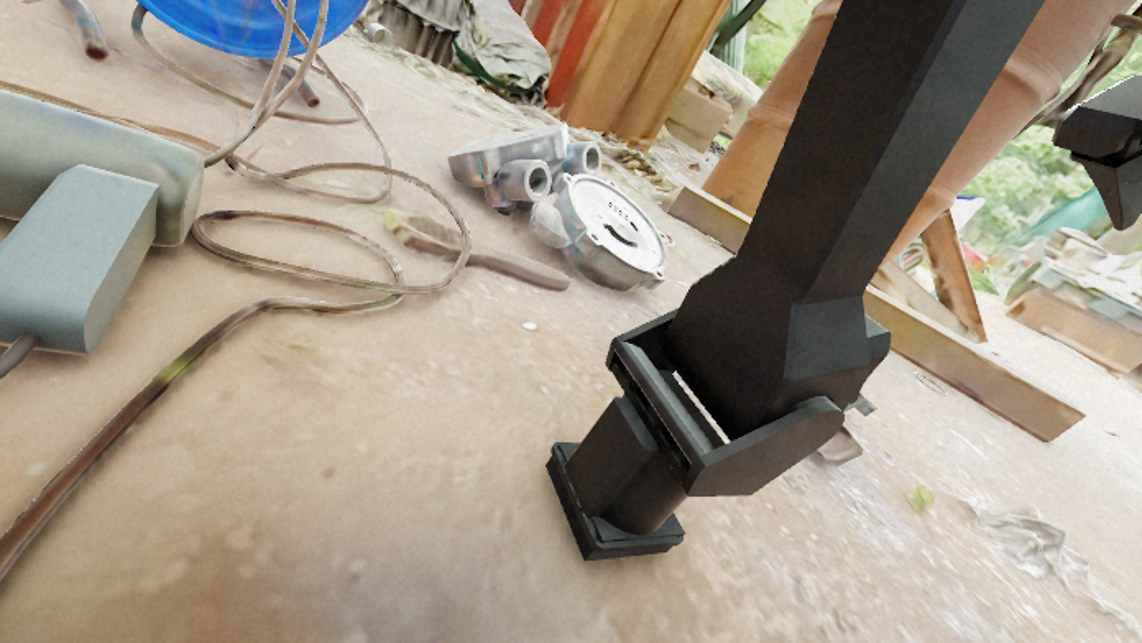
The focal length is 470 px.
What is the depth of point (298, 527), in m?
0.20
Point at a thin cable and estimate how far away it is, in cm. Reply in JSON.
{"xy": [331, 196], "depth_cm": 45.8}
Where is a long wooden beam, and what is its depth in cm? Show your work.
Position in the image: (1026, 392)
Endpoints: (954, 387), (979, 346)
Span in the image = √((979 - 954)² + (387 - 346)²) = 48 px
Physical span ≈ 9.3 cm
Distance = focal length · physical span / span in the image = 470 · 9.3 / 48 = 91.1 cm
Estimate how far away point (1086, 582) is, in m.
0.47
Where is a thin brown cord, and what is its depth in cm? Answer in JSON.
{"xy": [104, 439], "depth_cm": 19.2}
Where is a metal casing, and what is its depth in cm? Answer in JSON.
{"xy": [518, 165], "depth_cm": 57.5}
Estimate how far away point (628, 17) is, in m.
1.54
